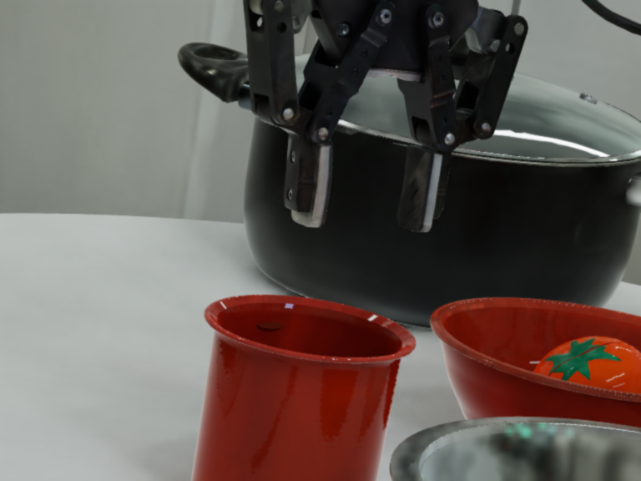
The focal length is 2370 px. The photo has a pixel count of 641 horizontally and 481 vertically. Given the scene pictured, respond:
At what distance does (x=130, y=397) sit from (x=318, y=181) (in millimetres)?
167

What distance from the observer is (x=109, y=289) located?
1.339m

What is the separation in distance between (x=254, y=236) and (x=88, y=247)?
0.102 meters

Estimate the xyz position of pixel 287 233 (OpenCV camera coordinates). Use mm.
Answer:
(-19, -4, 1376)

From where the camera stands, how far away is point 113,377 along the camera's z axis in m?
1.176

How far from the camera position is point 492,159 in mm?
1322

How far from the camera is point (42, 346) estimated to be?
120.9cm

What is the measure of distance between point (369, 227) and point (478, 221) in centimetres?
6.2

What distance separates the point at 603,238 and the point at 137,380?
332 millimetres

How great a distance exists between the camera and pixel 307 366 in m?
0.974

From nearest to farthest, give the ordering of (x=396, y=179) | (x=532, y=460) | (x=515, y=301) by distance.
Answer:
(x=532, y=460) → (x=515, y=301) → (x=396, y=179)

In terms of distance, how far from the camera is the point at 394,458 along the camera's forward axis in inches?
34.23

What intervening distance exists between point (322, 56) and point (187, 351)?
0.235m

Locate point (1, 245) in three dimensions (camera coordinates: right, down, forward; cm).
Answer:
(-18.9, 0.3, 139.9)

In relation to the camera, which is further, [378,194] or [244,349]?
[378,194]

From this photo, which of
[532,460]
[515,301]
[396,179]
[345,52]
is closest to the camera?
[532,460]

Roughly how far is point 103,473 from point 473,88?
0.809 feet

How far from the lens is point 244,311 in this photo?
103.8 centimetres

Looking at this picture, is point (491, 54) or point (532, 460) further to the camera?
point (491, 54)

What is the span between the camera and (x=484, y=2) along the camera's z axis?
1.829 metres

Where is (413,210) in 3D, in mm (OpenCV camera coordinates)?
(43, -14, 1086)

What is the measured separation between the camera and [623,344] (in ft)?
3.742

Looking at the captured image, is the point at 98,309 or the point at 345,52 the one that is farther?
the point at 98,309
